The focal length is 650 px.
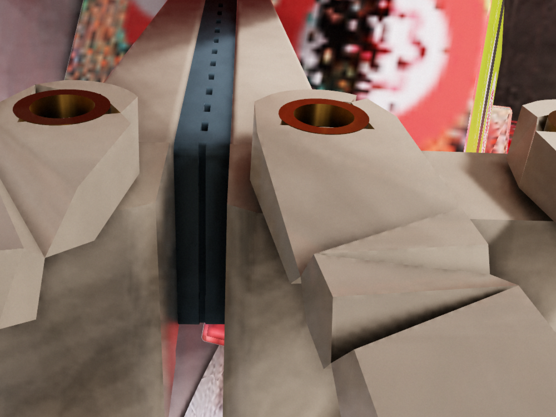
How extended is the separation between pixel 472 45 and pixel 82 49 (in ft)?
0.345

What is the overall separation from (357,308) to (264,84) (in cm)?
4.0

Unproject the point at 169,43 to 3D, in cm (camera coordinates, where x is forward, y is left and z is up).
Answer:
(7.2, 1.2, 1.8)

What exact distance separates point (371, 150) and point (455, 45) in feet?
0.403

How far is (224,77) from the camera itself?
0.066 metres

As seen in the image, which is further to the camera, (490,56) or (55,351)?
(490,56)

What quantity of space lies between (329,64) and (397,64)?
0.017 metres

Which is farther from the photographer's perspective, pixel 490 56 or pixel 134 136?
pixel 490 56

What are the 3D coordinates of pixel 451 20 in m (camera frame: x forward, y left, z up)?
(0.152, -0.040, 0.044)

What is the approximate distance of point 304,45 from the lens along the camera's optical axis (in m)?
0.163

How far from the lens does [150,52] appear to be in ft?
0.226

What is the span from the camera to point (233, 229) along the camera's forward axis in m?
0.042

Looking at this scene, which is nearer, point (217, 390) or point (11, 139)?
point (11, 139)

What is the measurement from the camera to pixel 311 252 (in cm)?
3.3

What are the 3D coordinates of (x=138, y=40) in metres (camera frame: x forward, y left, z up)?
(0.072, 0.015, 0.019)

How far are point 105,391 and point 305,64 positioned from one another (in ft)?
0.413

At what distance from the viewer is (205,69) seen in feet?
0.223

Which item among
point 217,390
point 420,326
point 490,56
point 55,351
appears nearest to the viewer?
point 420,326

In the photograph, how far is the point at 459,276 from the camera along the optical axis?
0.098 feet

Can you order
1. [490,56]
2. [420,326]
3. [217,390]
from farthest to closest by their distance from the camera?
[217,390], [490,56], [420,326]

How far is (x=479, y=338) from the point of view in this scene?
2.5 centimetres

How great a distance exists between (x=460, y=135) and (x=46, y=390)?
121 millimetres

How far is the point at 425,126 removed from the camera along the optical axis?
15.2 cm
